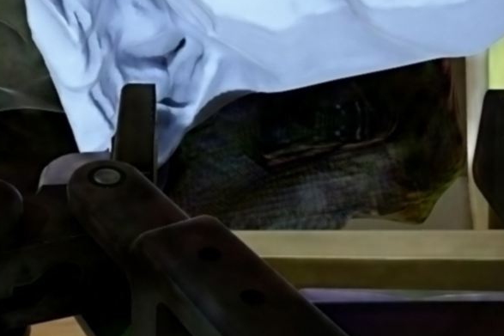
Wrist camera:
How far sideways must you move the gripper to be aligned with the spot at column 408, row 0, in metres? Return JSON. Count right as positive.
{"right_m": 0.062}

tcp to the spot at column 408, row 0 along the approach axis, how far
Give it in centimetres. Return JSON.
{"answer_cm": 13.8}

